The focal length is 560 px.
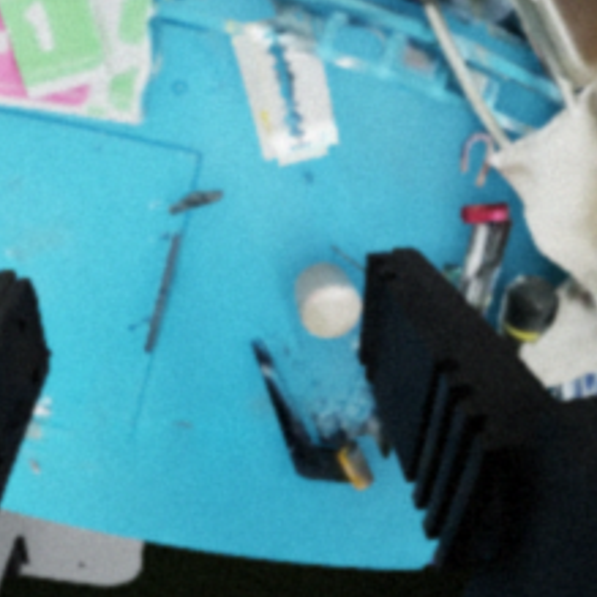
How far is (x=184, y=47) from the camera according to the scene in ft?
0.448

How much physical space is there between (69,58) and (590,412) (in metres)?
0.140

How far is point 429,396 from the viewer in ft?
0.170

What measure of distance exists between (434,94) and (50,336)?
14.3 centimetres

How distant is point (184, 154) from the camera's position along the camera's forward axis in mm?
150

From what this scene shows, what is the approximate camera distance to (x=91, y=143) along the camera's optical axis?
0.144 metres

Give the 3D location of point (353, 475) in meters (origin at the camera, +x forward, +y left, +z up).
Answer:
(0.206, -0.023, -0.067)

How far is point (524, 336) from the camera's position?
167 millimetres

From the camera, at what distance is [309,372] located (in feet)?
0.630

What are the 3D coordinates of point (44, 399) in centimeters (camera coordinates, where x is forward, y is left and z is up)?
(18.2, 8.9, -3.7)

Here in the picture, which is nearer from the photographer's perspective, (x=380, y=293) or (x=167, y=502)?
(x=380, y=293)

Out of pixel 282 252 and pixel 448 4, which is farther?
pixel 282 252

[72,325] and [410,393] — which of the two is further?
[72,325]

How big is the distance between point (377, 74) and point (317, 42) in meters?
0.019

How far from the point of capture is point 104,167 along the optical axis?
0.486ft

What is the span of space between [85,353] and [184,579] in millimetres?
1459

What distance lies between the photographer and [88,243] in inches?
6.22
